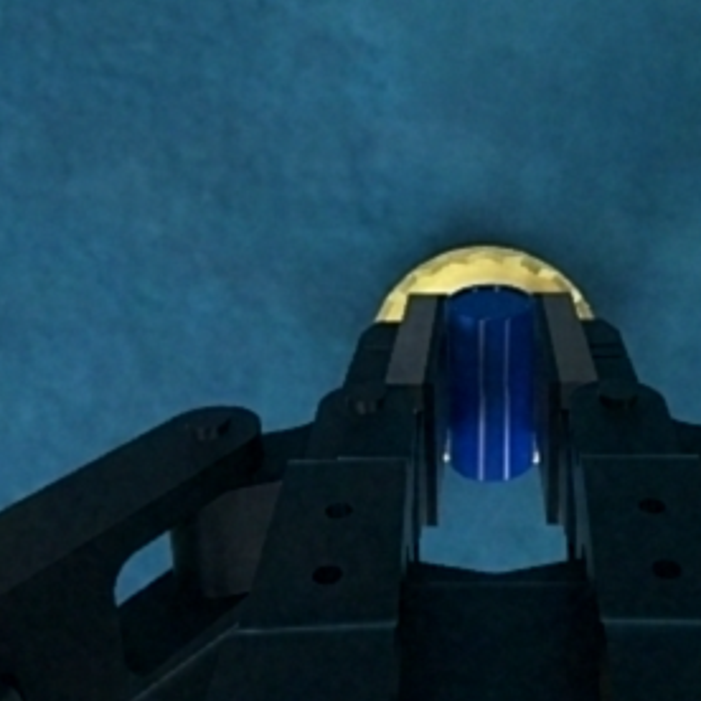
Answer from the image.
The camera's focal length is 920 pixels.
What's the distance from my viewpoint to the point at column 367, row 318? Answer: Around 0.202 m
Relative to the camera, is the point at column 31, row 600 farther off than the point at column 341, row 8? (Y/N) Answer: N
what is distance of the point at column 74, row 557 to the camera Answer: Around 0.096 m
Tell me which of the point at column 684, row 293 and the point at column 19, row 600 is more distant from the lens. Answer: The point at column 684, row 293
